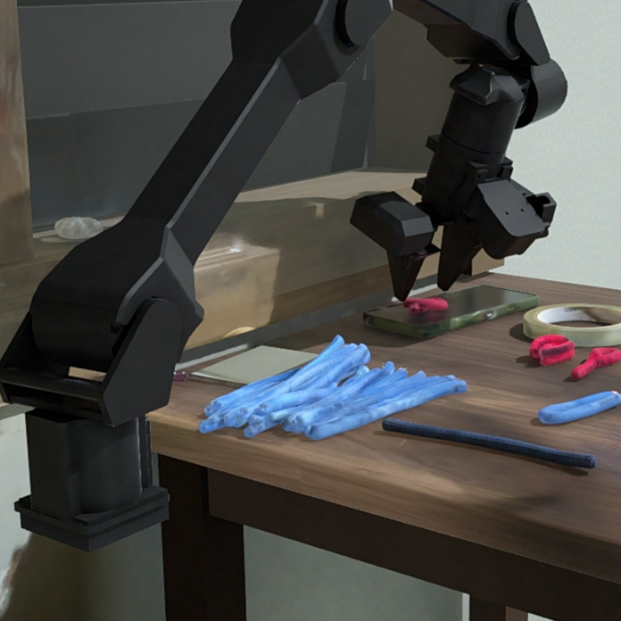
1. Which one is closer up, the dark blue cord located at (386, 425) or pixel (60, 292)?
Pixel (60, 292) is the nearer one.
2. Which one is closer up, pixel (390, 211) or pixel (308, 406)?
Pixel (308, 406) is the nearer one.
3. Which one is closer up, pixel (586, 222) or the black phone located at (398, 317)?
The black phone located at (398, 317) is the nearer one.
4. Which one is closer up, pixel (189, 533) or pixel (475, 260)?
Pixel (189, 533) is the nearer one.
5. Can you tell how far pixel (176, 549) is from the camera?
Depth: 1058 millimeters.
